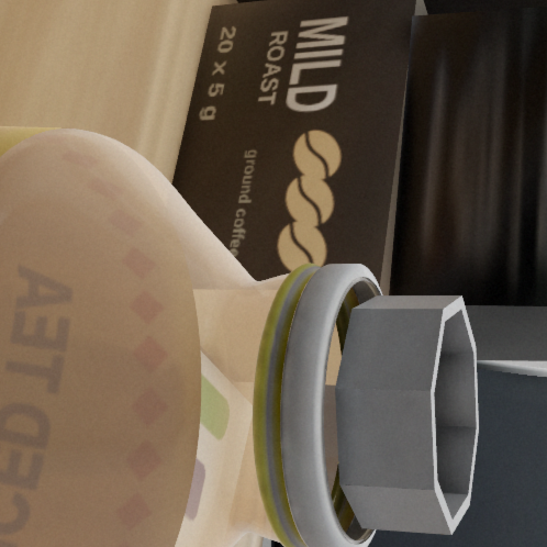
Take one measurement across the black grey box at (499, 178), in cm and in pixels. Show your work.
Actual size ≈ 14.7 cm
Edge pixels: (495, 360), (504, 10)
Size in pixels = sqrt((504 - 495)^2 + (360 - 10)^2) = 350 px
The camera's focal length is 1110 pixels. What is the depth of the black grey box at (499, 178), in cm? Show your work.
Depth = focal length * actual size / size in pixels = 1110 * 14.7 / 350 = 46.6 cm
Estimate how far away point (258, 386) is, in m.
0.11
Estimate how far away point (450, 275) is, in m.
0.43
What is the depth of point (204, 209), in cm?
46.6
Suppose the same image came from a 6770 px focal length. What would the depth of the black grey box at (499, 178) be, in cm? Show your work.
Depth = focal length * actual size / size in pixels = 6770 * 14.7 / 350 = 284.3 cm
